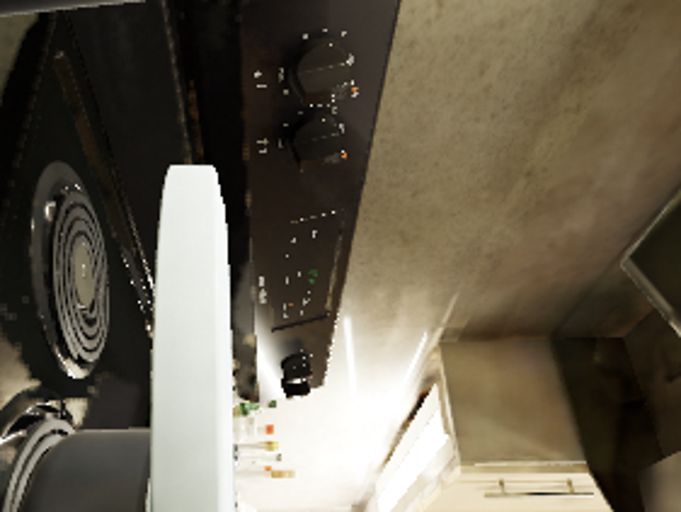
The point at [447, 52] — depth, in millimetres?
Answer: Approx. 718 mm
Looking at this photo, would you say the point at [459, 372] is nearer to the camera than the point at [117, 328]? Reply YES or NO.
Answer: NO
which of the point at [178, 316] and the point at [527, 481] does the camera see from farther away
Answer: The point at [527, 481]
Say the depth of the point at [209, 384]. Answer in millimetres.
Answer: Approx. 90 mm
